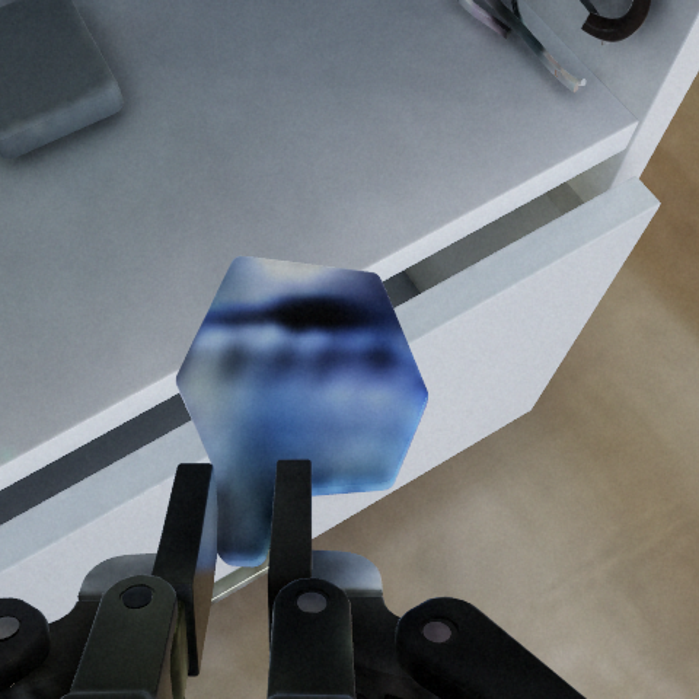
the dark grey charger lateral side relative to the gripper: left
sideways alignment to the spectacles: right by 5 in
Aim at the dark grey charger image vertical direction: up
the dark grey charger forward separation from the gripper tips along the approach axis: 8 in
